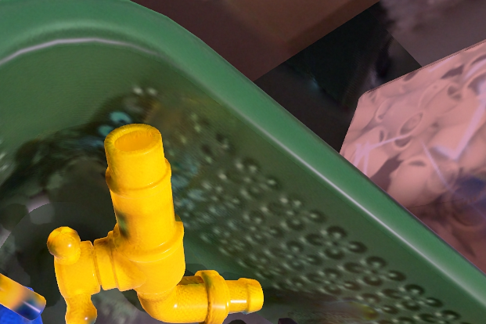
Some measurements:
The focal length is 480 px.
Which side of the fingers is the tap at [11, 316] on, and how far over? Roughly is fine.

6 cm left

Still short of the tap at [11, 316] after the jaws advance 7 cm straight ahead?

no

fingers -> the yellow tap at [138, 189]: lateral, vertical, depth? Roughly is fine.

2 cm left / 1 cm up / 5 cm forward

